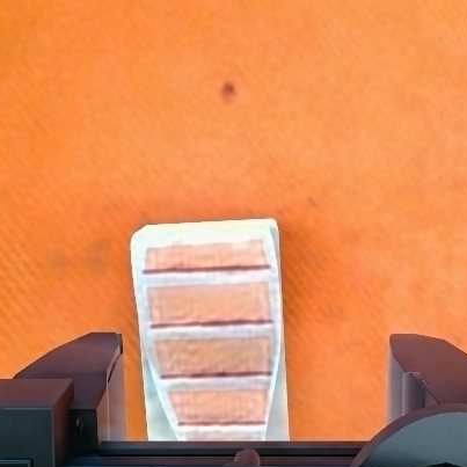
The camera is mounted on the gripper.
| measured fingertip distance to point [221, 99] (mm) | 81 |
